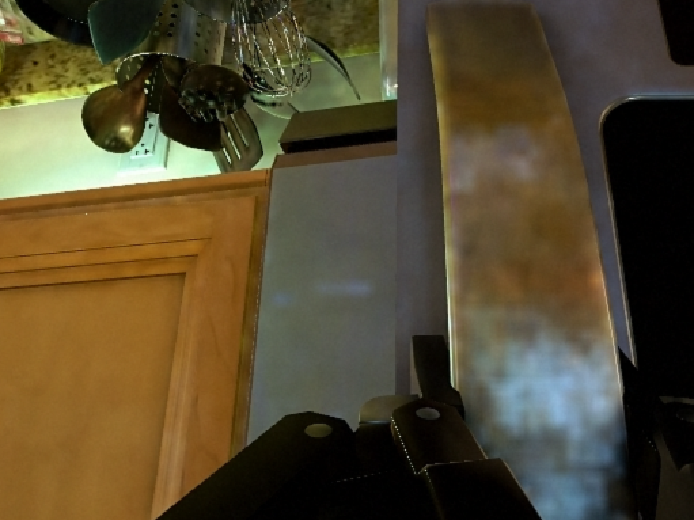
Can you tell me which is farther away, the dark teal spatula seen at (117,22) or pixel (338,224)?
a. the dark teal spatula seen at (117,22)
b. pixel (338,224)
a
Does the spoon seen at (116,126) fall at a range of less than 90 in from the camera?
a. Yes
b. No
a
Kindly provide the distance between the spoon seen at (116,126) and the dark teal spatula seen at (117,22).
a. 13.2 in
b. 4.9 in
c. 3.0 in
d. 8.1 in
d
Please identify which of the pasta server seen at (215,101) and pixel (150,323) is nearest the camera.
a. the pasta server seen at (215,101)
b. pixel (150,323)
b
Please tell me whether pixel (546,64) or pixel (596,492) is farther from the camera.
a. pixel (546,64)
b. pixel (596,492)
a
